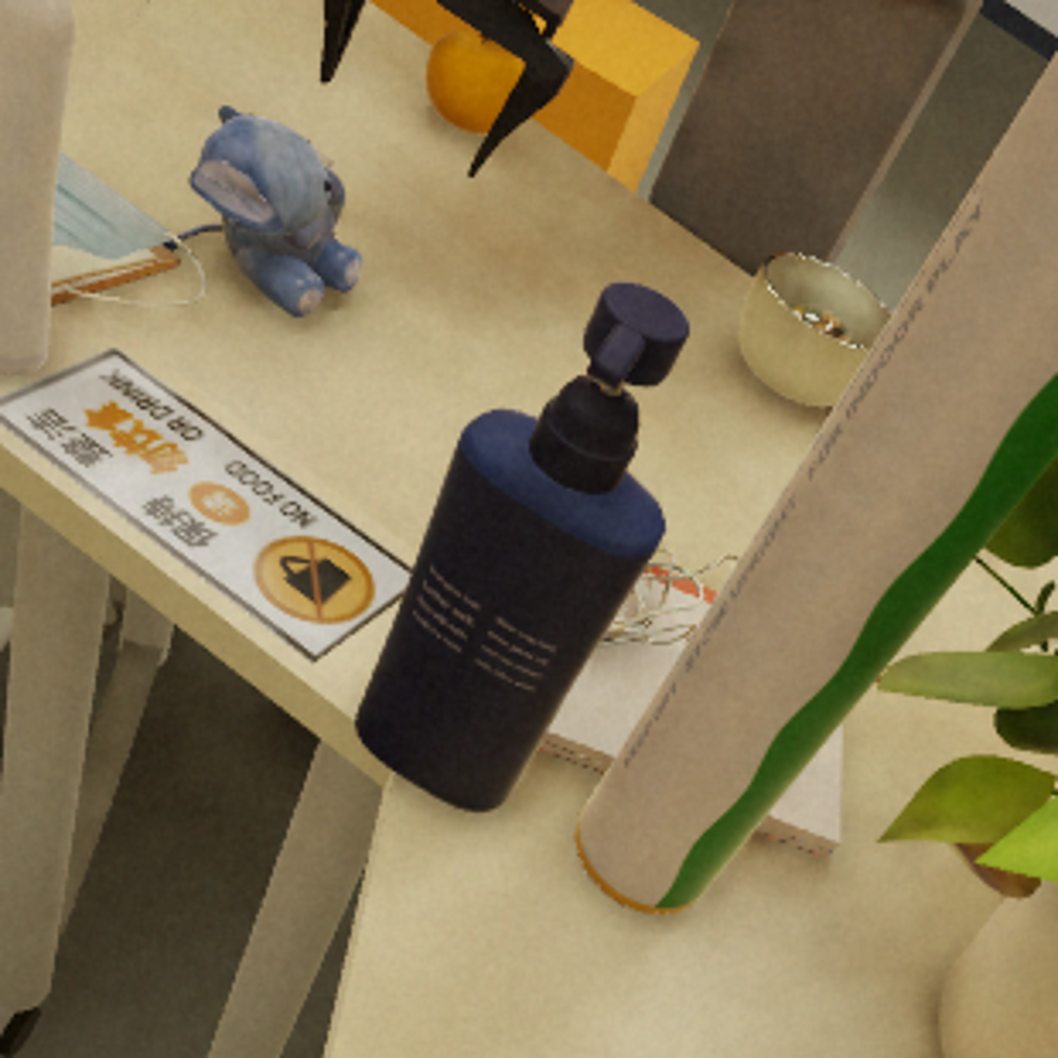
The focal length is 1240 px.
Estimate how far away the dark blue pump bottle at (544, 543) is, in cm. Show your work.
Real size ~ 7.7 cm
Opposite edges: (440, 491), (634, 588)
Size in the image = sqrt((634 - 440)**2 + (588 - 491)**2) = 217 px
Depth = focal length * real size / size in the image = 1240 * 7.7 / 217 = 44.0 cm
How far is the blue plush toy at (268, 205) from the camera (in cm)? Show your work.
Real size ~ 10.7 cm
Opposite edges: (198, 157), (359, 269)
Size in the image = sqrt((359 - 198)**2 + (269 - 157)**2) = 196 px
Depth = focal length * real size / size in the image = 1240 * 10.7 / 196 = 67.7 cm
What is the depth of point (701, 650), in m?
0.46
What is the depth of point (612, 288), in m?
0.39
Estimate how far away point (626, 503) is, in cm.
43.2
